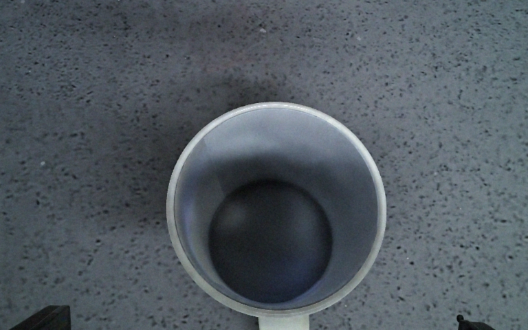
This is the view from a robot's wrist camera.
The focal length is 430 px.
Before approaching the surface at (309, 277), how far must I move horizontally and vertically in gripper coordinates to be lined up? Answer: 1.0 inches right, 1.8 inches down
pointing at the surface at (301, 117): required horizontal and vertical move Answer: 0.6 inches right, 1.9 inches up
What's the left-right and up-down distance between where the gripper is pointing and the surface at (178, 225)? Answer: 1.2 inches left, 0.5 inches up
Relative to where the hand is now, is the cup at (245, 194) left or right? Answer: left
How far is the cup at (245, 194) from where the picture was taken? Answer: 10.0 inches
